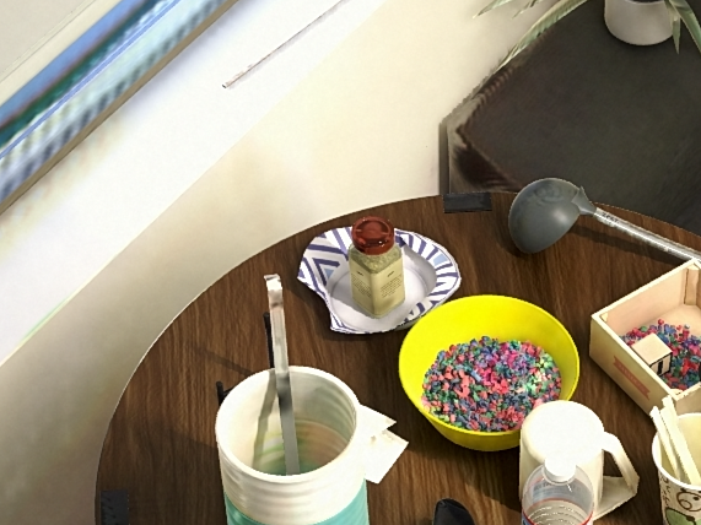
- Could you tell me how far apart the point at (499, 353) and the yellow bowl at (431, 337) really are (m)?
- 0.07 meters.
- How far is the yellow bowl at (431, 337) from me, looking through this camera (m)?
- 2.57 meters.
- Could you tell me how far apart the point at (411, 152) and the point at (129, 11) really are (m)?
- 0.49 meters.
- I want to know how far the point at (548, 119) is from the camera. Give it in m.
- 3.49 meters.
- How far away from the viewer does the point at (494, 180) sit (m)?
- 3.50 meters.
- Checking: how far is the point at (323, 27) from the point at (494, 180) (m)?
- 0.40 meters.
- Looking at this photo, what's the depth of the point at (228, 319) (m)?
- 2.65 meters.
